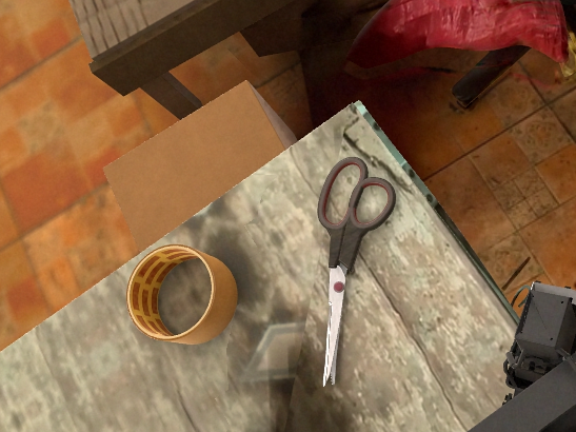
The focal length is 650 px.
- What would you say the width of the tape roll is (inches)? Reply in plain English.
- Just about 4 inches.
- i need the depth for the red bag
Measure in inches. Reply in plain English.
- The red bag sits about 45 inches away.
